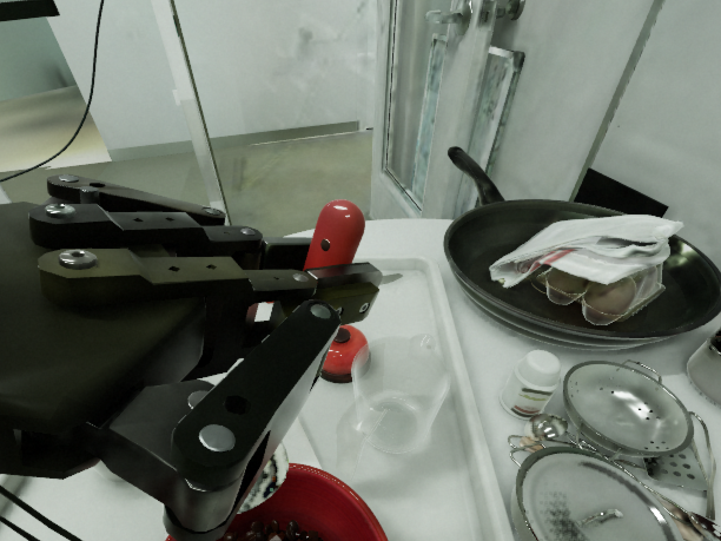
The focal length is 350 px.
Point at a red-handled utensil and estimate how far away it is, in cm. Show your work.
Position in the image: (336, 241)
Edges: (314, 232), (359, 245)
Apparent size = √((359 - 314)² + (245 - 232)²) = 47 px
True size ≈ 1.8 cm
Distance = focal length · true size / apparent size = 350 · 1.8 / 47 = 13.4 cm
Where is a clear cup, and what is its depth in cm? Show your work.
Position in the image: (391, 415)
Edges: (354, 398), (434, 419)
Apparent size = √((434 - 354)² + (419 - 398)²) = 83 px
True size ≈ 7.2 cm
Distance = focal length · true size / apparent size = 350 · 7.2 / 83 = 30.4 cm
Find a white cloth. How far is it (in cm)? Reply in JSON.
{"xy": [609, 253], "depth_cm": 39.3}
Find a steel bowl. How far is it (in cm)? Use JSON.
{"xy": [594, 404], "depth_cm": 35.6}
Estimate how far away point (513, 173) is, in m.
1.04
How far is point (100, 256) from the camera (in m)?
0.08
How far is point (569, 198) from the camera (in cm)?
84.4
